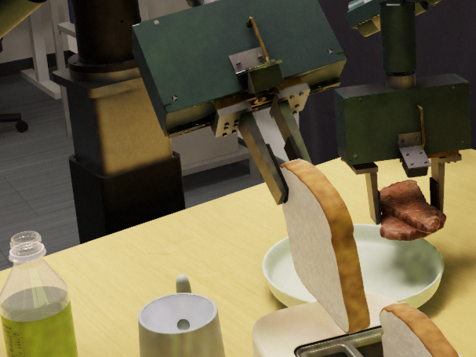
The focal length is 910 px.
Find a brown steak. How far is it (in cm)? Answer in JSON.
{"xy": [407, 234], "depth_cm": 105.0}
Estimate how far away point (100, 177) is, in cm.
136.7
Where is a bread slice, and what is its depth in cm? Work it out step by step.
Position in the image: (313, 231)
Edges: (306, 161), (339, 327)
Span in the image = √((339 - 306)² + (327 - 161)²) = 169 px
True span ≈ 12.1 cm
Depth = focal length · true span / span in the image = 910 · 12.1 / 169 = 65.2 cm
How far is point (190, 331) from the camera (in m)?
0.853
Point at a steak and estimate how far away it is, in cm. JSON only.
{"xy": [401, 194], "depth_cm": 112.5}
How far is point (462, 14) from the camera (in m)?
2.032
